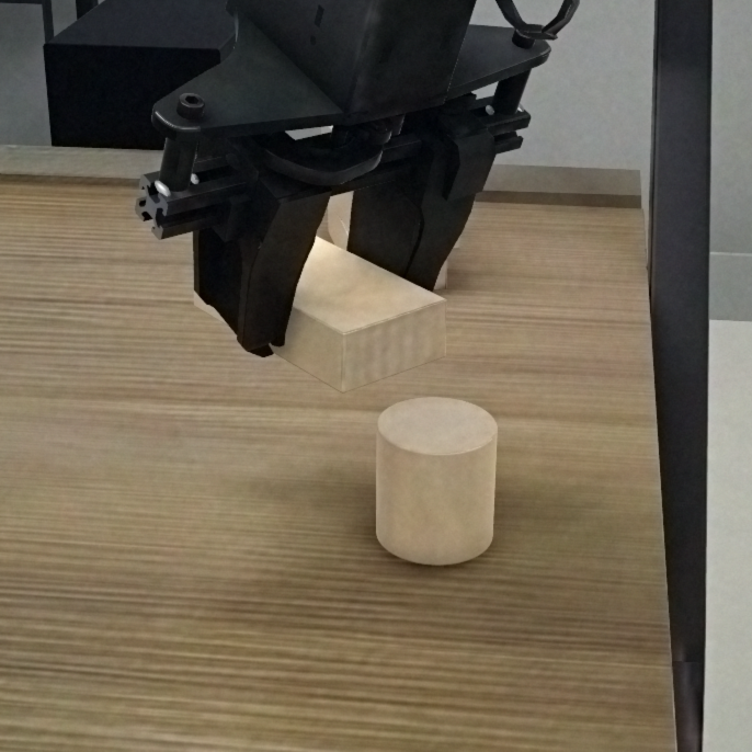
grip width for the wooden cylinder at (449, 467) (meters)	0.028
the wooden cylinder at (449, 467) longest visible dimension (meters)	0.041
depth at the wooden cylinder at (449, 467) (meters)	0.374
